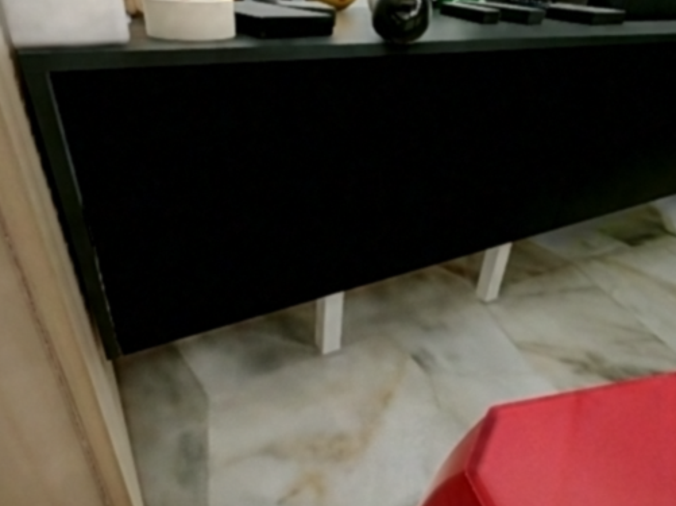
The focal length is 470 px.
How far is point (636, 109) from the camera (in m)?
0.86
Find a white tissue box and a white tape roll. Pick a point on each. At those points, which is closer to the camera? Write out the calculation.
White tissue box: at (62, 15), depth ≈ 40.5 cm
White tape roll: at (189, 15), depth ≈ 47.2 cm
Comparison: 40.5 < 47.2
Answer: white tissue box
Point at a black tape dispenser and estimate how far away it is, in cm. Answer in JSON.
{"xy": [391, 16], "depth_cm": 53.0}
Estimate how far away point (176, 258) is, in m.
0.56
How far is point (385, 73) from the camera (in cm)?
57.3
